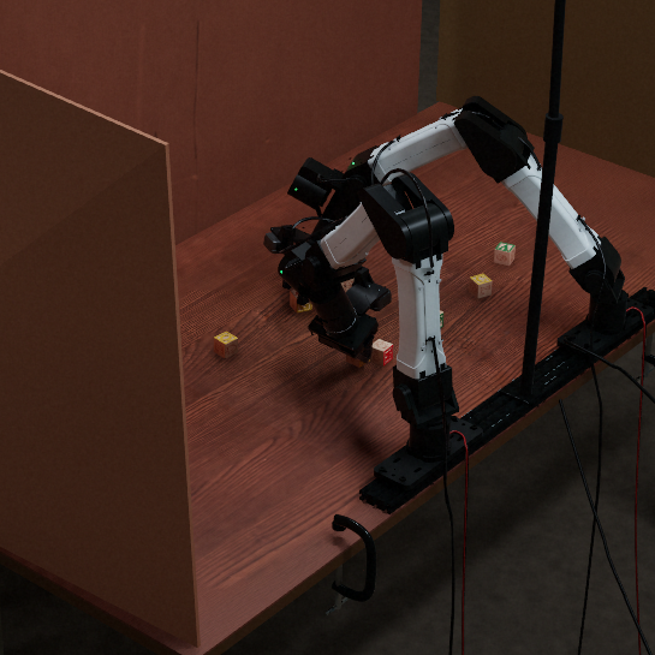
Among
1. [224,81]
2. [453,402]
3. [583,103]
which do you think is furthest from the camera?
[583,103]

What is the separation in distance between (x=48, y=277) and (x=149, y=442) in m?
0.254

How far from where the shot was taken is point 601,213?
4.098 m

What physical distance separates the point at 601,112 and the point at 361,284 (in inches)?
35.57

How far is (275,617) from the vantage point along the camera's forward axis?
4217mm

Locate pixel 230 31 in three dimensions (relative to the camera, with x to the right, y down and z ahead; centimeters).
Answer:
(-17.3, -52.7, 387.4)

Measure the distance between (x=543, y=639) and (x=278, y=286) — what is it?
0.900 m

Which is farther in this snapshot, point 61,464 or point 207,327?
point 207,327

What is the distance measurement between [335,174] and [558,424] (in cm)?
129.4

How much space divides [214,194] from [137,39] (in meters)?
0.418

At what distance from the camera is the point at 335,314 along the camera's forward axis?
346.0 cm

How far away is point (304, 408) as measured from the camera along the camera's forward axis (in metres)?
3.516

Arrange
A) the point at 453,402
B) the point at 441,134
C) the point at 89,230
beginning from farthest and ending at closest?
the point at 441,134, the point at 453,402, the point at 89,230

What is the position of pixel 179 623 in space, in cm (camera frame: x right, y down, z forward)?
(-20.4, 40.8, 299.9)

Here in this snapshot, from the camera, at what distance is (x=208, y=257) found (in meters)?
3.929

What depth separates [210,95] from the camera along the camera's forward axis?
3.894 metres

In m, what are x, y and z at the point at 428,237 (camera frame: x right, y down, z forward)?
(0.147, -0.132, 3.179)

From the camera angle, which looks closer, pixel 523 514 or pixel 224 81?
pixel 224 81

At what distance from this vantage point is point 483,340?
370.2 centimetres

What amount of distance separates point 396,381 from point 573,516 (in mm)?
1303

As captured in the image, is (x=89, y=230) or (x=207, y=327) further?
(x=207, y=327)

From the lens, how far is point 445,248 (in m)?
3.207

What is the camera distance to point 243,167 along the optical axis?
4046 mm
